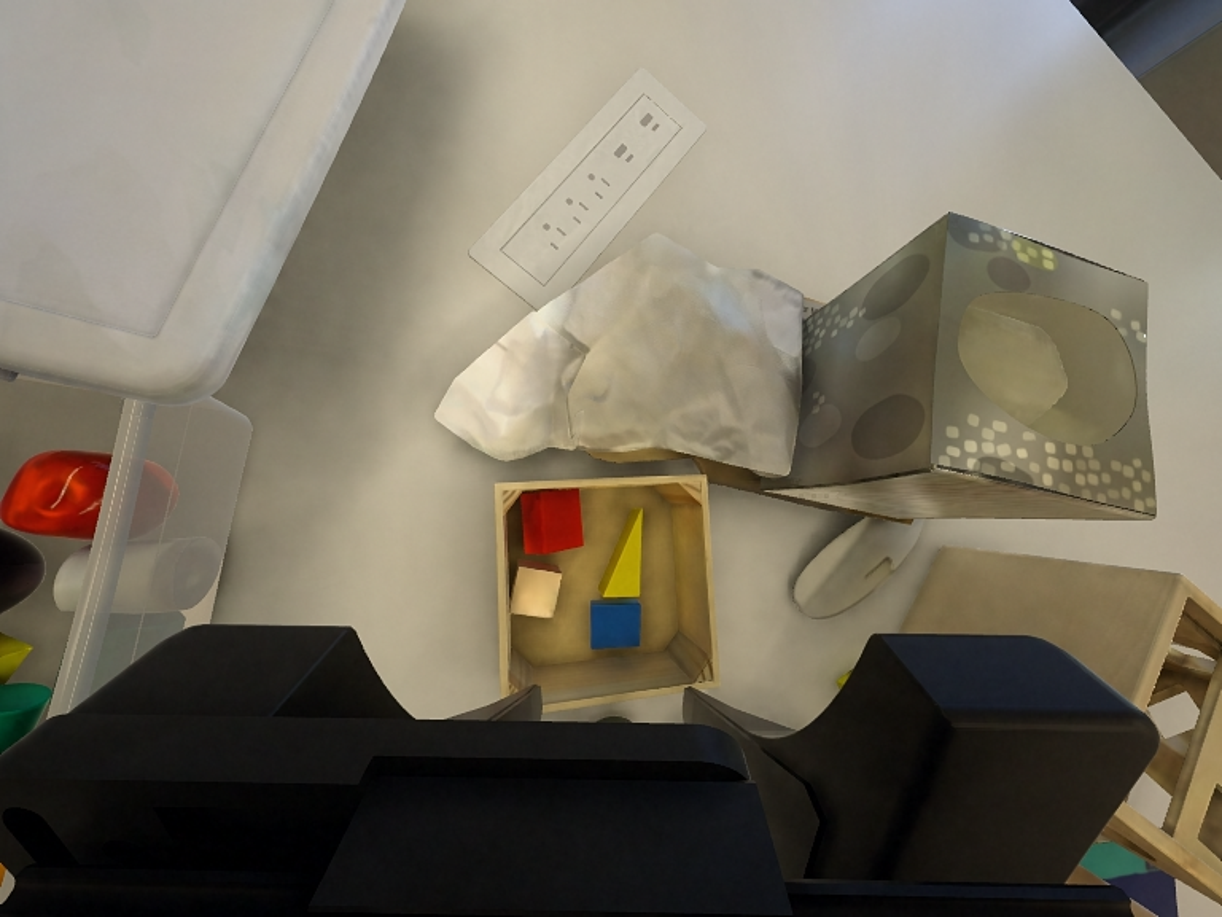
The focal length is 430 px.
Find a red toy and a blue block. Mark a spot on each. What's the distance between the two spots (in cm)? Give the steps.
Red toy: pixel (548, 508), depth ≈ 27.1 cm
Blue block: pixel (624, 628), depth ≈ 29.3 cm
Difference in the image plane ≈ 9.8 cm
Depth difference = 29.3 - 27.1 = 2.2 cm
Distance = √(difference in the image plane² + depth difference²) = √(9.8² + 2.2²) = 10.0 cm
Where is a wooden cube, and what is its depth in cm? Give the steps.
Location: (538, 594)
Edge pixels: (530, 616), (540, 562)
Size in pixels = √((540 - 530)² + (616 - 562)²) = 55 px
Physical size ≈ 3.5 cm
Distance = focal length × physical size / size in pixels = 430 × 3.5 / 55 = 27.4 cm
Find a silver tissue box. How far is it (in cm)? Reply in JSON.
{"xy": [918, 394], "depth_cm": 17.6}
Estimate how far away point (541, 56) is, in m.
0.339
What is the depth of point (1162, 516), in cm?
43.9
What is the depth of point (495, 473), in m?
0.304
